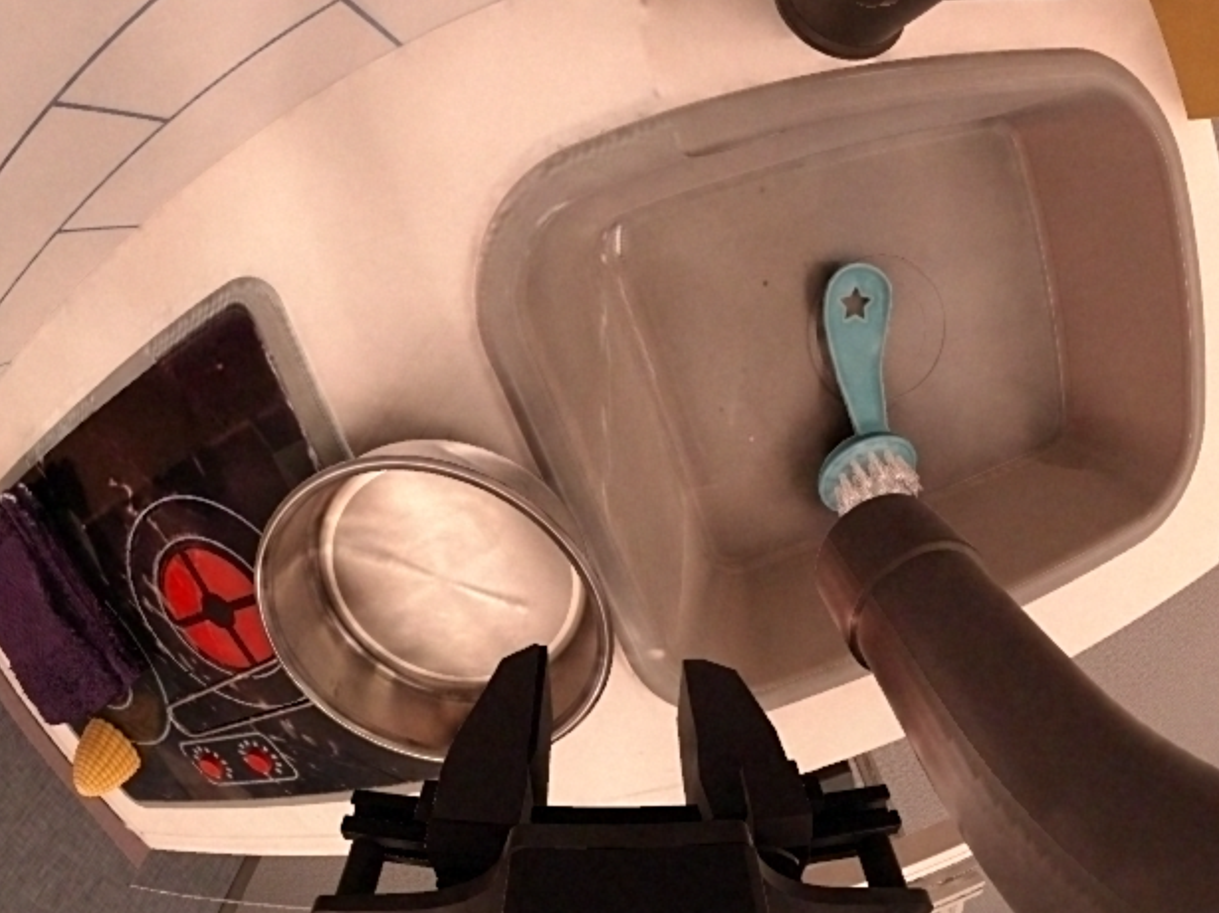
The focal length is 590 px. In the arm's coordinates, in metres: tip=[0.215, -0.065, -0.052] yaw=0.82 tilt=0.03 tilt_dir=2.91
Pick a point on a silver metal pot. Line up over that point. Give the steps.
Silver metal pot: pixel (377, 628)
Going straight down, the gripper lands at: (617, 592)
Error right in the image ≈ -0.078 m
Error up in the image ≈ -0.016 m
Image right, in the arm's axes = (cos(yaw), sin(yaw)) = (cos(0.82), sin(0.82)) = (0.682, 0.731)
Image up, in the arm's axes = (-sin(yaw), cos(yaw)) = (-0.731, 0.682)
Move = error right · image right + error up · image up = -0.078 · (0.682, 0.731) + (-0.016) · (-0.731, 0.682) = (-0.042, -0.068) m
Target = tip + move = (0.215, -0.065) + (-0.042, -0.068) = (0.173, -0.133) m
Length of the move = √((-0.042)² + (-0.068)²) = 0.080 m
Lined up to begin with (within 0.02 m)? 0.080 ≥ 0.02, so no
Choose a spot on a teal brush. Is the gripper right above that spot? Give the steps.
Teal brush: pixel (877, 466)
Going straight down, the gripper lands at: (617, 592)
Error right in the image ≈ 0.094 m
Error up in the image ≈ 0.026 m
Image right, in the arm's axes = (cos(yaw), sin(yaw)) = (cos(0.82), sin(0.82)) = (0.682, 0.731)
Image up, in the arm's axes = (-sin(yaw), cos(yaw)) = (-0.731, 0.682)
Move = error right · image right + error up · image up = 0.094 · (0.682, 0.731) + 0.026 · (-0.731, 0.682) = (0.045, 0.086) m
Target = tip + move = (0.215, -0.065) + (0.045, 0.086) = (0.260, 0.021) m
Length of the move = √(0.045² + 0.086²) = 0.097 m
Lined up (within 0.02 m)? 0.097 ≥ 0.02, so no
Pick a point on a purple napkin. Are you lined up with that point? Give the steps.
Purple napkin: pixel (74, 680)
Going straight down, the gripper lands at: (617, 592)
Error right in the image ≈ -0.233 m
Error up in the image ≈ -0.049 m
Image right, in the arm's axes = (cos(yaw), sin(yaw)) = (cos(0.82), sin(0.82)) = (0.682, 0.731)
Image up, in the arm's axes = (-sin(yaw), cos(yaw)) = (-0.731, 0.682)
Move = error right · image right + error up · image up = -0.233 · (0.682, 0.731) + (-0.049) · (-0.731, 0.682) = (-0.123, -0.204) m
Target = tip + move = (0.215, -0.065) + (-0.123, -0.204) = (0.092, -0.269) m
Length of the move = √((-0.123)² + (-0.204)²) = 0.238 m
Lined up (within 0.02 m)? 0.238 ≥ 0.02, so no
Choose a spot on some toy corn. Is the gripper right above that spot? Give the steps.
Toy corn: pixel (100, 745)
Going straight down, the gripper lands at: (617, 592)
Error right in the image ≈ -0.258 m
Error up in the image ≈ -0.103 m
Image right, in the arm's axes = (cos(yaw), sin(yaw)) = (cos(0.82), sin(0.82)) = (0.682, 0.731)
Image up, in the arm's axes = (-sin(yaw), cos(yaw)) = (-0.731, 0.682)
Move = error right · image right + error up · image up = -0.258 · (0.682, 0.731) + (-0.103) · (-0.731, 0.682) = (-0.101, -0.259) m
Target = tip + move = (0.215, -0.065) + (-0.101, -0.259) = (0.114, -0.324) m
Length of the move = √((-0.101)² + (-0.259)²) = 0.278 m
Lined up (within 0.02 m)? 0.278 ≥ 0.02, so no
